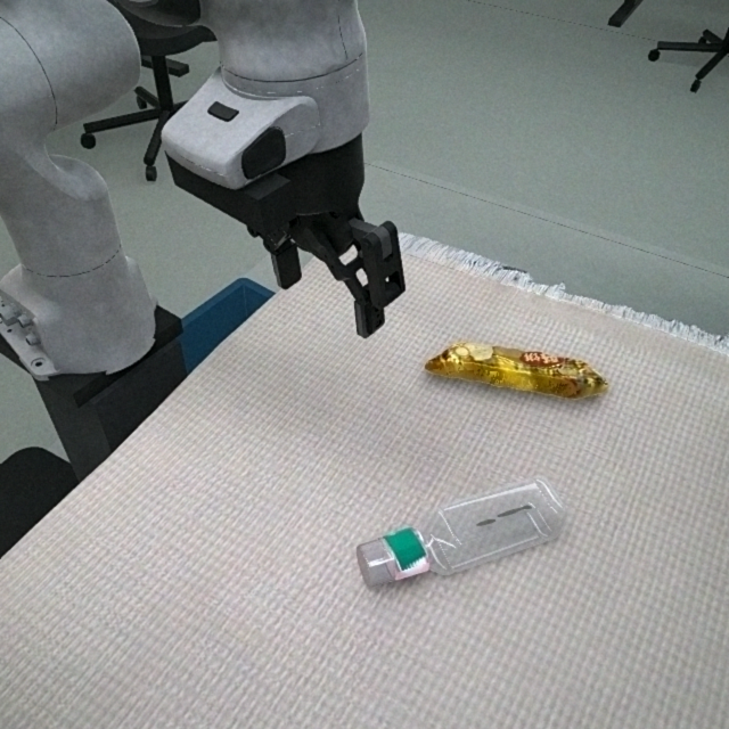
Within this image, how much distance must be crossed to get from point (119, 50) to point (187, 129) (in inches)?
13.64

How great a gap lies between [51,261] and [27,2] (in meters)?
0.245

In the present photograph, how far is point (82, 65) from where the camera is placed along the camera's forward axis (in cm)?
64.1

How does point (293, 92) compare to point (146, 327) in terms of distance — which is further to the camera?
point (146, 327)

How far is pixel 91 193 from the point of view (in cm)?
71.4

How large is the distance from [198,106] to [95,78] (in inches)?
12.52

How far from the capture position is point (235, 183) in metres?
0.388

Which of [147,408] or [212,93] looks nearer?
[212,93]

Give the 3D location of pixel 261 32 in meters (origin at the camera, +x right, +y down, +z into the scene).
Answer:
(-0.055, -0.177, 0.369)

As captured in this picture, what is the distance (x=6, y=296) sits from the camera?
84.9 centimetres

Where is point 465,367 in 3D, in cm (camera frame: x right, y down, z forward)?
(12.5, 0.4, 85.6)

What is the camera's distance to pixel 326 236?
48.6 centimetres

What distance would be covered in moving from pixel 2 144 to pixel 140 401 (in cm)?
37.8

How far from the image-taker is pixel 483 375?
857mm

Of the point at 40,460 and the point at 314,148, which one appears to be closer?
the point at 314,148

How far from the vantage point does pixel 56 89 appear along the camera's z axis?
0.628m

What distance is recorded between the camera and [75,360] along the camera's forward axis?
2.694 ft
